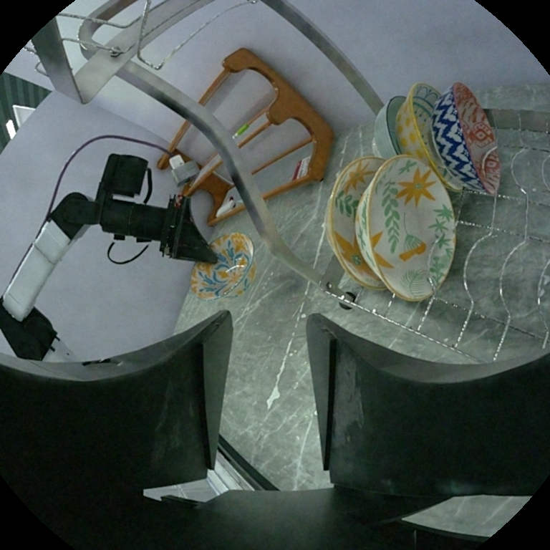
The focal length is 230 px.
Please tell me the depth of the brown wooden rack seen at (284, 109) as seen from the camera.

~383 millimetres

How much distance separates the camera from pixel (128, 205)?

~301 millimetres

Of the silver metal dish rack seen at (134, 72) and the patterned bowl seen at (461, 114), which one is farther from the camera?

the patterned bowl

